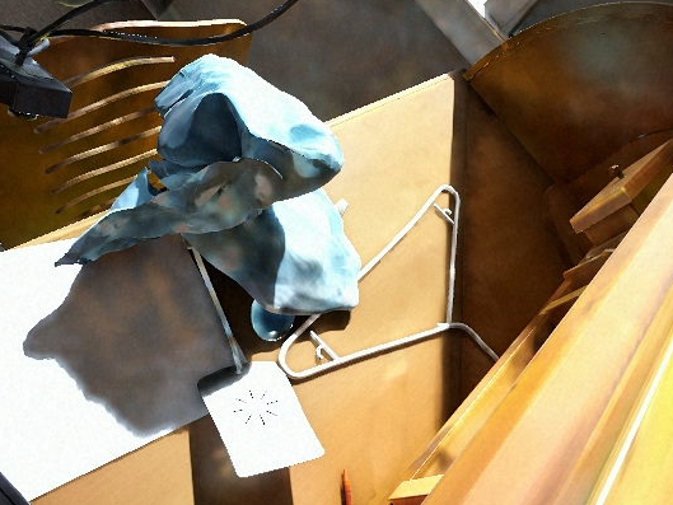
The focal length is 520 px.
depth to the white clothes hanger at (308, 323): 60 centimeters
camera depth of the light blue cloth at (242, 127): 48 centimeters
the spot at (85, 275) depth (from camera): 52 centimeters
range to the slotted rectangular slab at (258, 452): 47 centimeters
